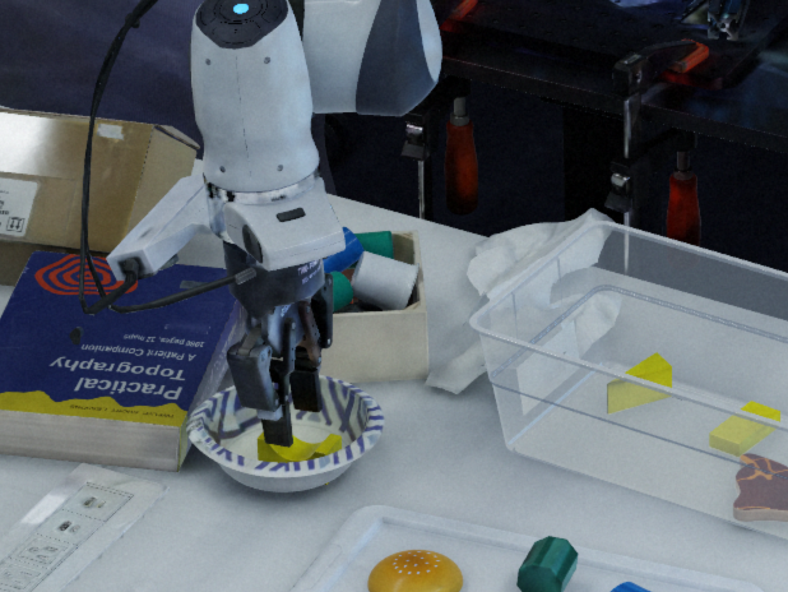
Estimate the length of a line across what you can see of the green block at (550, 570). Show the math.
Physical span ~ 3.7 cm
Opposite edges: (526, 557), (569, 581)
Span in the image = sqrt((569 - 526)**2 + (581 - 557)**2) = 49 px
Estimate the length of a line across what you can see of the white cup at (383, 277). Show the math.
Physical span ~ 4.0 cm
Opposite edges: (377, 305), (389, 257)
Span in the image = sqrt((389 - 377)**2 + (305 - 257)**2) = 49 px
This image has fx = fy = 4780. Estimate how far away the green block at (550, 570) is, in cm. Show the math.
Distance = focal length * physical span / span in the image = 4780 * 3.7 / 49 = 360.9 cm
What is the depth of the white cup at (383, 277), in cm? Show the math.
Distance = focal length * physical span / span in the image = 4780 * 4.0 / 49 = 390.2 cm
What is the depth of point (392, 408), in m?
3.807
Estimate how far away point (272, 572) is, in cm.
361.5
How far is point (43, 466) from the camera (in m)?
3.743
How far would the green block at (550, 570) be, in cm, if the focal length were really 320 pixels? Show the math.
Distance = focal length * physical span / span in the image = 320 * 3.7 / 49 = 24.2 cm
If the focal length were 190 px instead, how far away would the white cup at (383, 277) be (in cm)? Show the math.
Distance = focal length * physical span / span in the image = 190 * 4.0 / 49 = 15.5 cm
